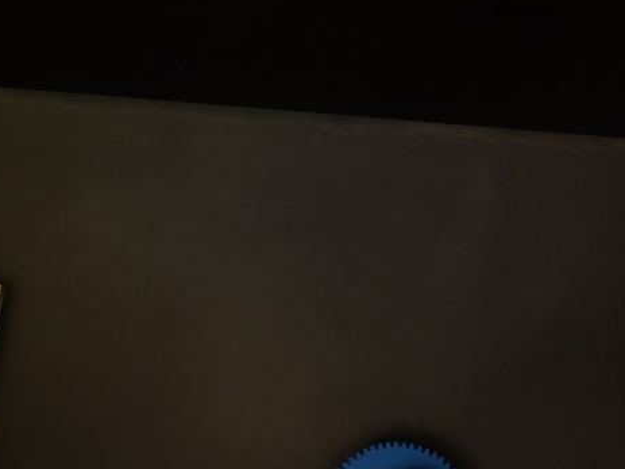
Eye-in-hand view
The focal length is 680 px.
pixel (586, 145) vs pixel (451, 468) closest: pixel (451, 468)
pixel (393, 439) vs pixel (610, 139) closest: pixel (393, 439)
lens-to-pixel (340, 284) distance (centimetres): 29.6
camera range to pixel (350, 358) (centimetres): 28.7
